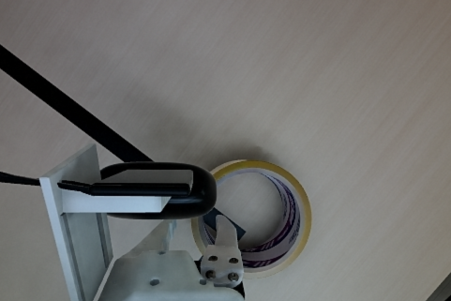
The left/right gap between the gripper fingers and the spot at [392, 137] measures 7.1 inches to the right.
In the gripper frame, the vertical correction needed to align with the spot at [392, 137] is 1.9 inches up.
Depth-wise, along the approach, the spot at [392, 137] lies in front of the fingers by 2.4 inches.
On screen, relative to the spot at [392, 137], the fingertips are lower.
